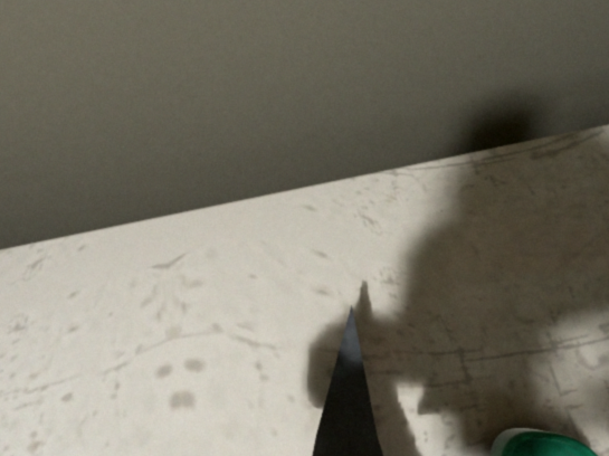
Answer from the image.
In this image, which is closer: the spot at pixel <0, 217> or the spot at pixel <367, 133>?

The spot at pixel <367, 133> is closer.

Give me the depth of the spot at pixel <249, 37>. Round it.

The depth is 27 centimetres.

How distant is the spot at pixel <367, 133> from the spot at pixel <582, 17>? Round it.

Estimated: 24 centimetres.

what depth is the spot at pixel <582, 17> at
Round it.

Looks like 28 centimetres.

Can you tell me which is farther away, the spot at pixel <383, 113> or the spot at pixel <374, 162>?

The spot at pixel <374, 162> lies farther out.

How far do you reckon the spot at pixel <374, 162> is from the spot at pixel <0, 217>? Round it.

About 56 centimetres apart.

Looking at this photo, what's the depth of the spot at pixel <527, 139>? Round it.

Its depth is about 44 centimetres.

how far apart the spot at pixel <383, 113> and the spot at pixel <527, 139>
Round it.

Just about 28 centimetres.

